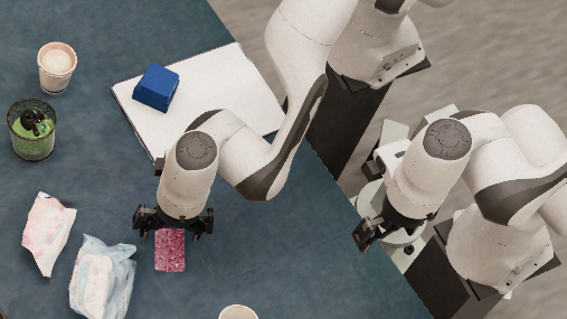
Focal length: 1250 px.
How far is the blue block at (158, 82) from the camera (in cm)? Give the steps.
Real size ≈ 8.4 cm
Opposite edges: (148, 106), (165, 67)
Apparent size = √((165 − 148)² + (106 − 67)²) = 43 px
Distance from the camera = focal length × real size ÷ apparent size = 1250 × 8.4 ÷ 43 = 244.2 cm
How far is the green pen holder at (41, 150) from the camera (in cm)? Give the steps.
Real size ≈ 12.6 cm
Opposite edges: (31, 97), (31, 162)
Apparent size = 162 − 97 = 65 px
Distance from the camera = focal length × real size ÷ apparent size = 1250 × 12.6 ÷ 65 = 242.3 cm
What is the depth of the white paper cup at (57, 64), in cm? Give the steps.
Real size ≈ 10.7 cm
Opposite edges: (57, 42), (57, 95)
Apparent size = 95 − 42 = 53 px
Distance from the camera = focal length × real size ÷ apparent size = 1250 × 10.7 ÷ 53 = 252.4 cm
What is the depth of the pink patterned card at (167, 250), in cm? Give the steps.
Real size ≈ 5.4 cm
Opposite edges: (155, 250), (184, 250)
Apparent size = 184 − 155 = 29 px
Distance from the camera = focal length × real size ÷ apparent size = 1250 × 5.4 ÷ 29 = 232.8 cm
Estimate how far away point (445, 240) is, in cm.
244.9
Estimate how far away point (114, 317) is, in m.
2.197
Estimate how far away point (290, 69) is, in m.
2.039
